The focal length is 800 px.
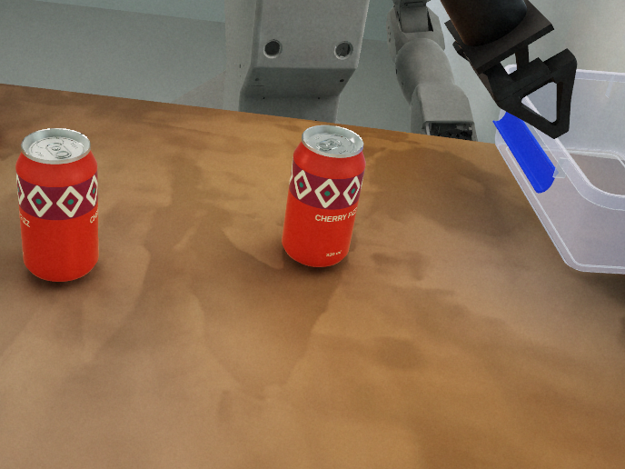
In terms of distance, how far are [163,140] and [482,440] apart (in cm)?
50.2

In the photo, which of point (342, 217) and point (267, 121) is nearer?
point (342, 217)

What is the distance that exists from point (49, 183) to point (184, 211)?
0.198 m

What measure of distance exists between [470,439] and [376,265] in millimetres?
212

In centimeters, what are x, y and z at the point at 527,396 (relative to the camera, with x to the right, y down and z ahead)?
(17.0, 12.8, 64.7)

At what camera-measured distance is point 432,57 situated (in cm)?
153.0

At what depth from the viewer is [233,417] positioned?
58.5cm

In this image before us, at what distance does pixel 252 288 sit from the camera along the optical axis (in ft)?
2.334

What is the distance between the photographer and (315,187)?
27.34 inches

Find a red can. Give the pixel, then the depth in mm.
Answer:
(328, 185), 691 mm

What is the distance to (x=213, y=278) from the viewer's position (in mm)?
715

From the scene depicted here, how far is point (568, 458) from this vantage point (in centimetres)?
60.0

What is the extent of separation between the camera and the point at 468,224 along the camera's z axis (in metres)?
0.850

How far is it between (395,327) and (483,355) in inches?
2.99

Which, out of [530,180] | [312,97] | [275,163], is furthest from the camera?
[312,97]

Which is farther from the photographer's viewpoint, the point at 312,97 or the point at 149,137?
the point at 312,97

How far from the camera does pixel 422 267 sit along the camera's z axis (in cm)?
77.4

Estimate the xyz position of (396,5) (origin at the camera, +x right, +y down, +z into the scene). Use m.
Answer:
(0.176, -0.481, 1.694)
